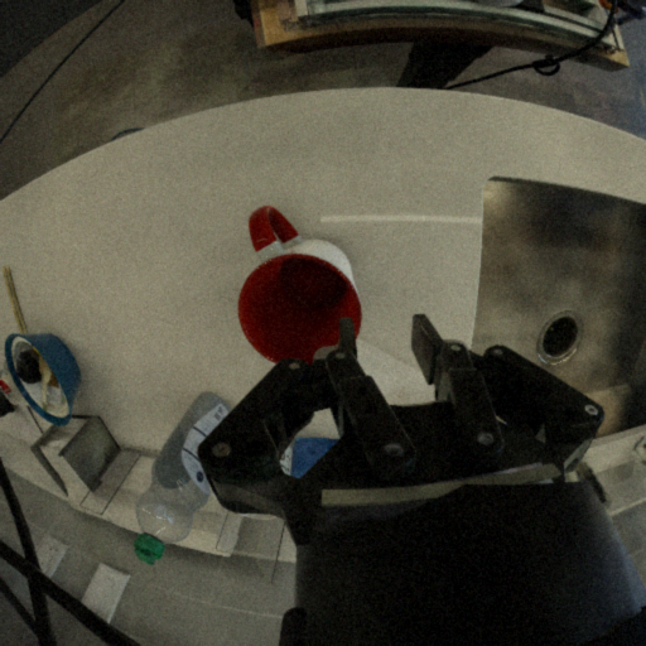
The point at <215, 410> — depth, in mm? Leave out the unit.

367

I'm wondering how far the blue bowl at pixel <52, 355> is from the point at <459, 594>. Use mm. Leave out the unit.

527

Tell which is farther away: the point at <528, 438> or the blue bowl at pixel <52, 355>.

blue bowl at pixel <52, 355>

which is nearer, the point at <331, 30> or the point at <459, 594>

point at <459, 594>

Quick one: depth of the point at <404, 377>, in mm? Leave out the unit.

355

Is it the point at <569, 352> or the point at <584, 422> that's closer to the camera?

point at <584, 422>

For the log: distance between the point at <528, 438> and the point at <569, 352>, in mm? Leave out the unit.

620

